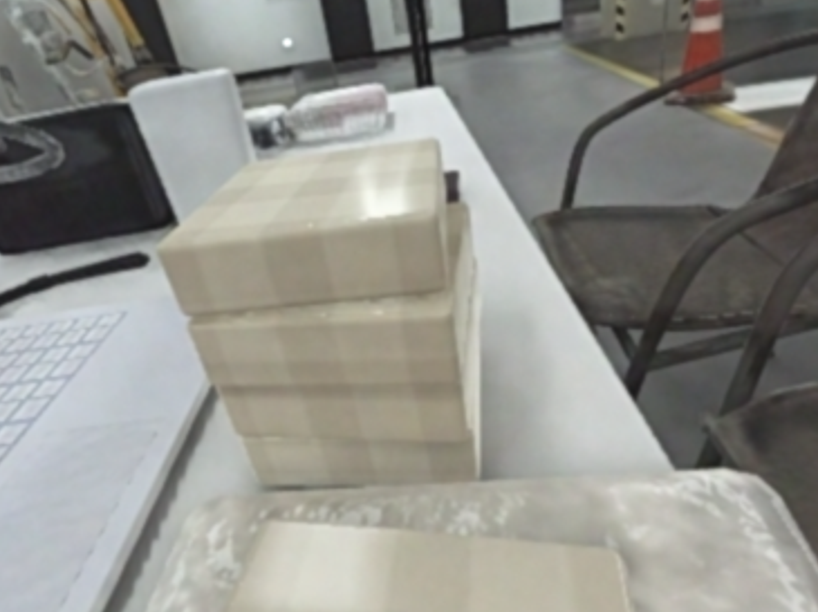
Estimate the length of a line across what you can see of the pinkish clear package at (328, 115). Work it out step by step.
True size ≈ 16.1 cm
Edges: (284, 122), (387, 106)
Size in pixels = sqrt((387 - 284)^2 + (122 - 106)^2) = 104 px
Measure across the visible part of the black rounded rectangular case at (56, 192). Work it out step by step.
True size ≈ 13.8 cm
Edges: (43, 112), (66, 246)
Size in pixels = sqrt((66 - 43)^2 + (246 - 112)^2) = 136 px
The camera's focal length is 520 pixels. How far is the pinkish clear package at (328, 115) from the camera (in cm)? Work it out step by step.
Distance from the camera = focal length * true size / size in pixels = 520 * 16.1 / 104 = 80.5 cm
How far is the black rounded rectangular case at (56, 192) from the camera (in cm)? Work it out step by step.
Distance from the camera = focal length * true size / size in pixels = 520 * 13.8 / 136 = 52.8 cm
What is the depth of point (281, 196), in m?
0.21
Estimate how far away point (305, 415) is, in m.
0.21
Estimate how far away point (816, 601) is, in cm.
14.0
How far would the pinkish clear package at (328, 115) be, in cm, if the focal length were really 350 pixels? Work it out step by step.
Distance from the camera = focal length * true size / size in pixels = 350 * 16.1 / 104 = 54.2 cm
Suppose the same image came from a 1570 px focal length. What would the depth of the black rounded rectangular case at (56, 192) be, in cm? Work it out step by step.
Distance from the camera = focal length * true size / size in pixels = 1570 * 13.8 / 136 = 159.3 cm
